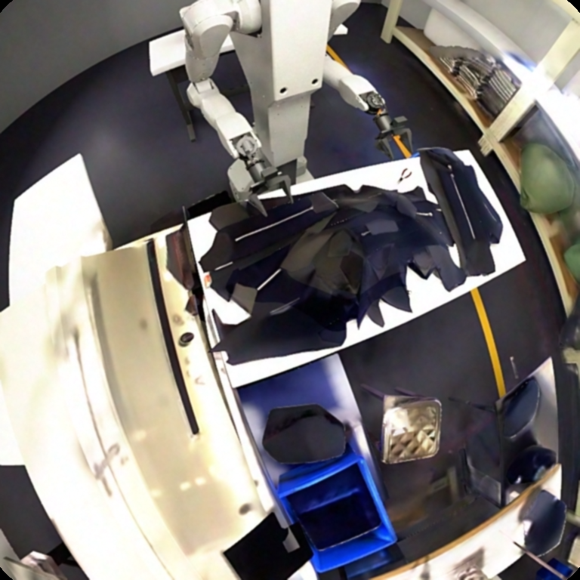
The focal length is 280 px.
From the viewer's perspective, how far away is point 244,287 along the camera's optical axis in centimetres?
89.0

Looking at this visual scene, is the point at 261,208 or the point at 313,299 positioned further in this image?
the point at 313,299

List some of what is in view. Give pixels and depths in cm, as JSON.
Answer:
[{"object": "long black bar", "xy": [151, 246], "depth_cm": 101.9}, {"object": "dark garment", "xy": [295, 216], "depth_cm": 94.3}]

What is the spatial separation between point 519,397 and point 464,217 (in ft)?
3.373

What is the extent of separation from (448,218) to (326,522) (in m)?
1.423

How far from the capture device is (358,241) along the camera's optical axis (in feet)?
2.747

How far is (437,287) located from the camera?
93.5cm

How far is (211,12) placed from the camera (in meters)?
0.424

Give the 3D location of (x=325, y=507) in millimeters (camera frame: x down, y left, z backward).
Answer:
(949, -156, -937)

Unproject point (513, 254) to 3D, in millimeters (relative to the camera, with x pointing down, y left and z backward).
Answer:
(-164, -1021, -970)

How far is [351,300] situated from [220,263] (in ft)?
1.500

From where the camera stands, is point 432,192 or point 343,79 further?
point 432,192

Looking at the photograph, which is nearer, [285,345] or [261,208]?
[261,208]

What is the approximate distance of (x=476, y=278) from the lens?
0.944 metres

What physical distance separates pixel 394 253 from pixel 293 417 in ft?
2.346

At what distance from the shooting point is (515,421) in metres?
1.023

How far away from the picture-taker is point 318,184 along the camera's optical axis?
39.80 inches

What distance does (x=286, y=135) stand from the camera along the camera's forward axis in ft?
3.383
